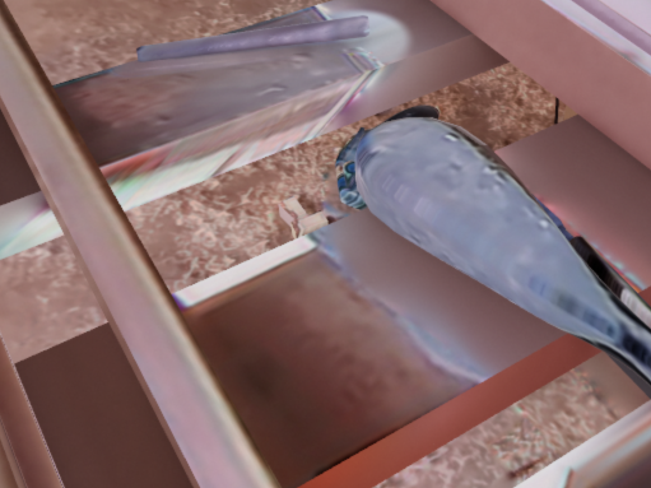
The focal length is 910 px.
Pixel x=627, y=149 appears at a camera distance of 38 inches.
Measured from the camera, pixel x=649, y=130 is 37 inches away.
The distance from the camera to the blue-grey teardrop-shaped utensil at x=478, y=212 is 33 inches.
The camera is separated from pixel x=649, y=135 by 37 inches.
